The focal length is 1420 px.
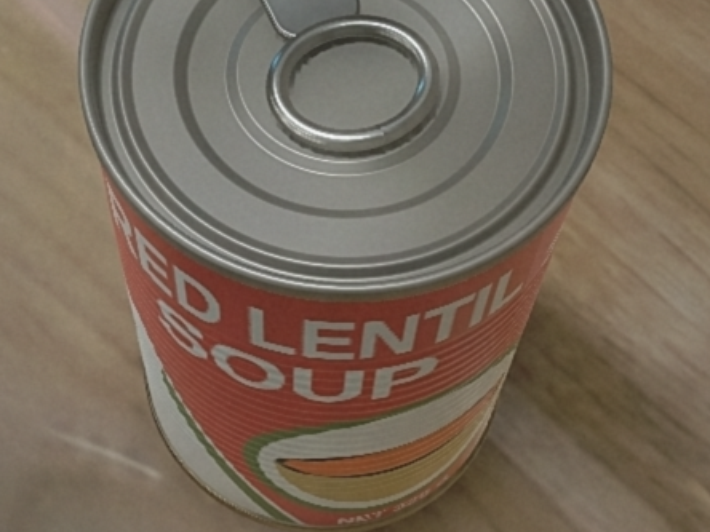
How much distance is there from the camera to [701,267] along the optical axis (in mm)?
281

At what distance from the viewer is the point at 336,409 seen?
198 millimetres

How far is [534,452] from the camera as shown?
0.861ft

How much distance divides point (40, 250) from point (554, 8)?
129 mm

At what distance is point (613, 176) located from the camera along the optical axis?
290 mm

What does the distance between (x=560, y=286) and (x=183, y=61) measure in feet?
0.390

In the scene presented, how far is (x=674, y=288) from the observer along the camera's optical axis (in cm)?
27.9

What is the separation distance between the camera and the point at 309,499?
0.236 meters

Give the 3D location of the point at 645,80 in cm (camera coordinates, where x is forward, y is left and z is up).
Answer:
(30.0, -6.1, 3.9)

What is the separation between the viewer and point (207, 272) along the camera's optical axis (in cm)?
16.9

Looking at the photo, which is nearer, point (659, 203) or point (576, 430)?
point (576, 430)

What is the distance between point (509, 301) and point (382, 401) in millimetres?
24

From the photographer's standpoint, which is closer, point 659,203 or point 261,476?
point 261,476

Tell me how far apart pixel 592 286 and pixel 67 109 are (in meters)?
0.112

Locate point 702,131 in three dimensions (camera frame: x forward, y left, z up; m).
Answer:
(0.295, -0.071, 0.028)

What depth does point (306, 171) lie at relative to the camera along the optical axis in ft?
0.574

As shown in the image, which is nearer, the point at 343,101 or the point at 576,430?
the point at 343,101

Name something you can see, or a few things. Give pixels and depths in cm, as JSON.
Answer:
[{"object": "can", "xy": [397, 18], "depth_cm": 18.5}]
